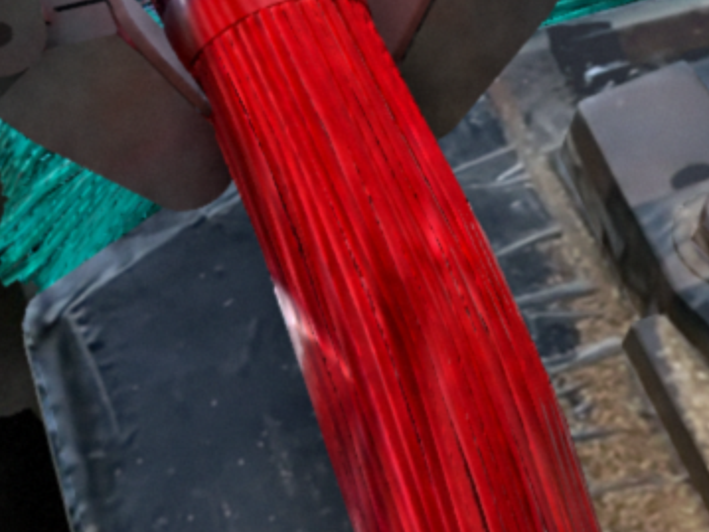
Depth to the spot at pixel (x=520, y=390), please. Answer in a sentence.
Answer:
The spot at pixel (x=520, y=390) has a depth from the camera of 218 mm.
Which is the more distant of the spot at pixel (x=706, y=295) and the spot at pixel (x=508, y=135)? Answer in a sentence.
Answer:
Given the spot at pixel (x=706, y=295) and the spot at pixel (x=508, y=135), the farther one from the lens is the spot at pixel (x=508, y=135).
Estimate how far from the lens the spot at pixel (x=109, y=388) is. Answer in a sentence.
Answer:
The depth of the spot at pixel (x=109, y=388) is 277 mm.
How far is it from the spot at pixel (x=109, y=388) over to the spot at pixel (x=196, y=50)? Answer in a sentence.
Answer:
In the real scene, the spot at pixel (x=109, y=388) and the spot at pixel (x=196, y=50) are separated by 83 mm, point to point.
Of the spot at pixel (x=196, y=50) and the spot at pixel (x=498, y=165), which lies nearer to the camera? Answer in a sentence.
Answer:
Between the spot at pixel (x=196, y=50) and the spot at pixel (x=498, y=165), the one closer to the camera is the spot at pixel (x=196, y=50).
